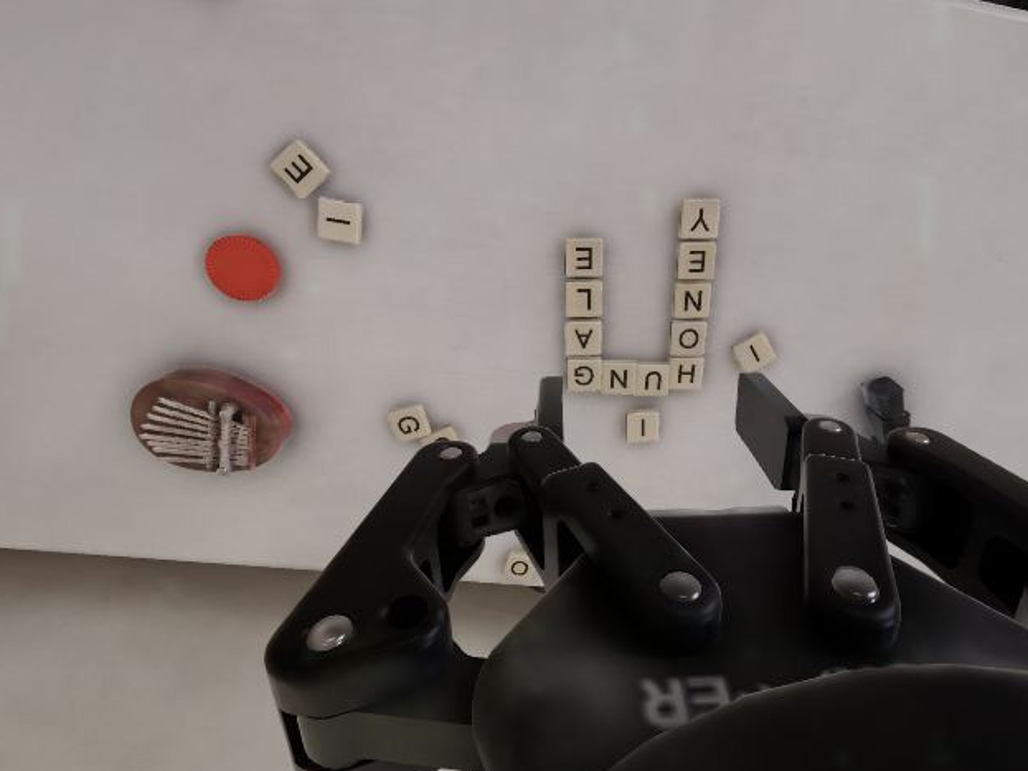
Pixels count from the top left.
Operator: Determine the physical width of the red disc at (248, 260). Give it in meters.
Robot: Approximately 0.034m.
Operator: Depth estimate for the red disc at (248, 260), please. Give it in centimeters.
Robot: Approximately 24.8cm.
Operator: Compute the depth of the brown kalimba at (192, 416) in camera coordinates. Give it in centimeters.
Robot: Approximately 25.4cm.
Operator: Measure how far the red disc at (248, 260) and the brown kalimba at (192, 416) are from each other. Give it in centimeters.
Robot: Approximately 8.3cm.
